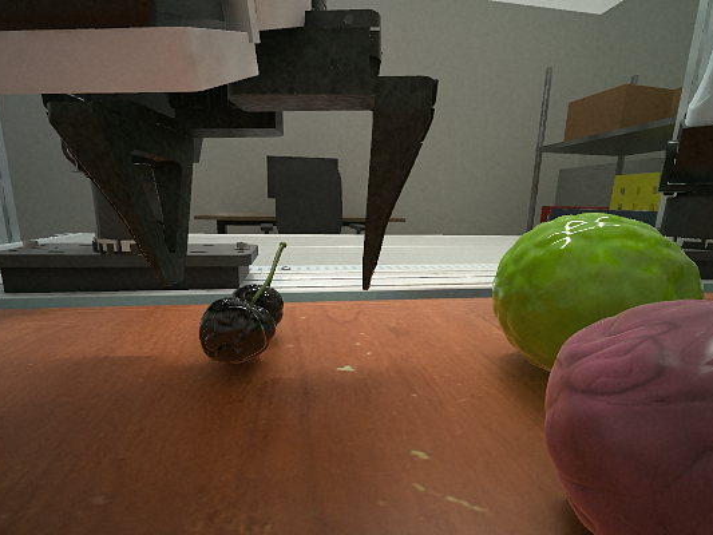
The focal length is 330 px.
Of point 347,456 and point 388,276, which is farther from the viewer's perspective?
point 388,276

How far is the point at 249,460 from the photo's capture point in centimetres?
9.5

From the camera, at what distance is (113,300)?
0.253 m

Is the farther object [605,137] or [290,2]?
[605,137]

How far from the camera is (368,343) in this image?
0.178 metres

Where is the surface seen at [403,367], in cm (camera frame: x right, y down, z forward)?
(2.1, 4.6, 15.3)

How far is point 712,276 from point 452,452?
46.5 centimetres

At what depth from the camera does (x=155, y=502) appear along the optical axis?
0.264ft

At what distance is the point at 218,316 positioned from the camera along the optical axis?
134mm

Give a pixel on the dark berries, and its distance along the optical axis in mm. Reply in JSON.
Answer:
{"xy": [229, 327], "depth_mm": 132}

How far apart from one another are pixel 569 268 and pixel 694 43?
35.39 inches

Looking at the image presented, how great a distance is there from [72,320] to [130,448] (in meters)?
0.147

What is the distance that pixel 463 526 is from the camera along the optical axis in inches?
3.07

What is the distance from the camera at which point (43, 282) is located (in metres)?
0.257

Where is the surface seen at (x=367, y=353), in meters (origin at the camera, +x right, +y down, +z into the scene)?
(0.005, 0.043, 0.165)

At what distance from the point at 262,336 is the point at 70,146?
101 mm

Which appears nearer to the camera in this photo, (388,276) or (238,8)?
(238,8)

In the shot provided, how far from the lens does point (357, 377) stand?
0.467 feet
